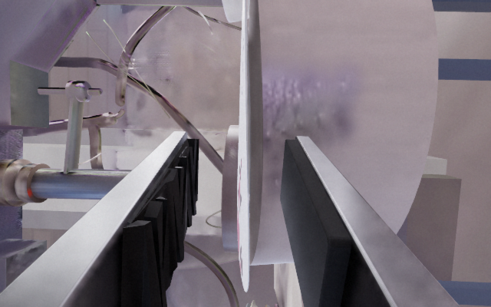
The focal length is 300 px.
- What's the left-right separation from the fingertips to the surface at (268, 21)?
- right 1.1 centimetres
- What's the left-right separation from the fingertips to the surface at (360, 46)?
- right 4.8 centimetres
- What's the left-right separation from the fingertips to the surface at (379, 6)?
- right 5.8 centimetres
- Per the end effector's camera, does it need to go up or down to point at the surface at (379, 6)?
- up
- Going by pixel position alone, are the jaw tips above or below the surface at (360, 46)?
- below
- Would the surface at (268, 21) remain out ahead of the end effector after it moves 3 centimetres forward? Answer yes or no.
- yes
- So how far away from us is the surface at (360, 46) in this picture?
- roughly 12.3 centimetres
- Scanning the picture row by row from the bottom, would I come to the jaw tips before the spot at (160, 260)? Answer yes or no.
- no
